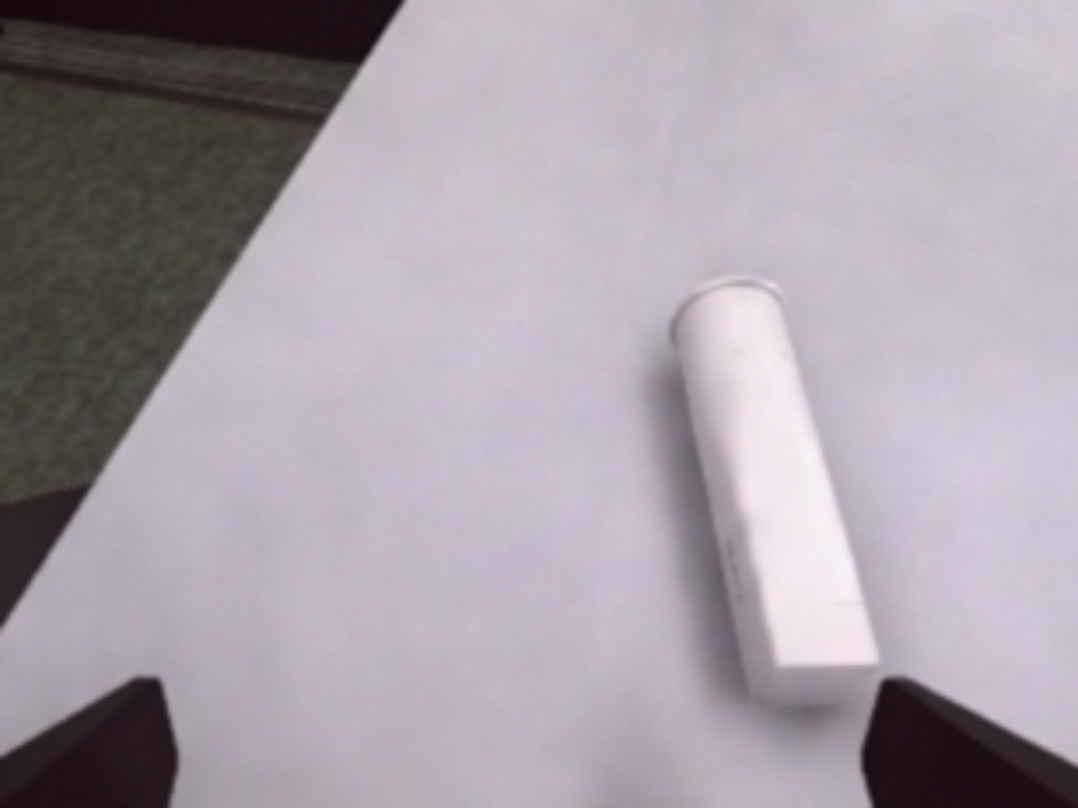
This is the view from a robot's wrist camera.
**Question:** With the gripper opened to 1 centimeter, will the white tapered container fit between the fingers?
[A] No
[B] Yes
**Answer:** A

